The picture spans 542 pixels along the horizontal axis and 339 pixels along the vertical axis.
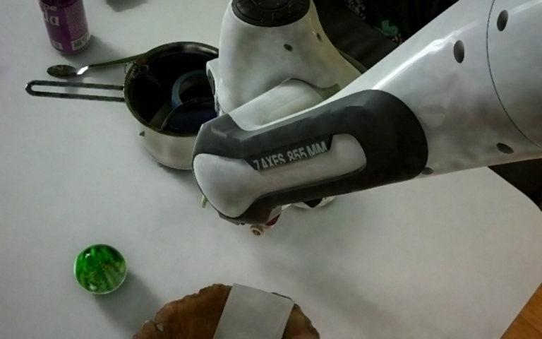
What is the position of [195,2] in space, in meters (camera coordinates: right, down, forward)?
(-0.134, -0.298, 1.141)

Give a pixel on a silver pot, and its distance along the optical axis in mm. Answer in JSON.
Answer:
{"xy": [177, 157], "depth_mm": 920}

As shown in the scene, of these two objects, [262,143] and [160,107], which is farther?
[160,107]

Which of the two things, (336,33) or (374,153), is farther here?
(336,33)

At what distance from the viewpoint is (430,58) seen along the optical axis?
35.7cm

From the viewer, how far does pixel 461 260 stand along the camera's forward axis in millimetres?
913

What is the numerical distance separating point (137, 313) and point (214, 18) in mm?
545

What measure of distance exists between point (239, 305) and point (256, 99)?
0.340m

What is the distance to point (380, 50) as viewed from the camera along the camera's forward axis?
1401 millimetres

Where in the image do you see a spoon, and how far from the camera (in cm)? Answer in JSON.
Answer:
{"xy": [62, 69], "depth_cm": 102.7}

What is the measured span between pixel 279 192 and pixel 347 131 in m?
0.101

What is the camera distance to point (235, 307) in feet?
2.617

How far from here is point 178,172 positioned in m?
0.952

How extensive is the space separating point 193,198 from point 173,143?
0.092 m

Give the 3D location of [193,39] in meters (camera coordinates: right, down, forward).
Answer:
(-0.134, -0.223, 1.095)

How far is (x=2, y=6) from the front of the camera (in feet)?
3.607

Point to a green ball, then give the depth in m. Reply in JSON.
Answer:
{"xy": [104, 264], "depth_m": 0.810}

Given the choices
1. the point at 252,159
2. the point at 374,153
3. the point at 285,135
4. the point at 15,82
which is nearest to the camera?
the point at 374,153

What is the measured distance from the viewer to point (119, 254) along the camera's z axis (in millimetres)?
835

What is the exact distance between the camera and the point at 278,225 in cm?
91.9

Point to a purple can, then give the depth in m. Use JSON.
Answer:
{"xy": [62, 37], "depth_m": 1.014}
